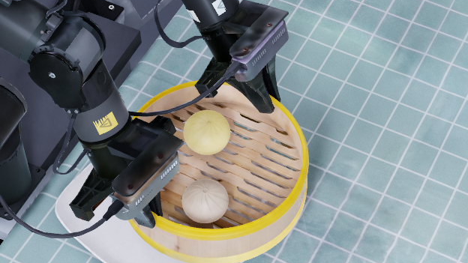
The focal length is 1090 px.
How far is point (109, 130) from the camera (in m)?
1.084
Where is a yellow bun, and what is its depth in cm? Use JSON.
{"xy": [205, 124], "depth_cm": 126.4}
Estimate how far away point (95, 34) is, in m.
1.057
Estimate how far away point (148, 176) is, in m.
1.051
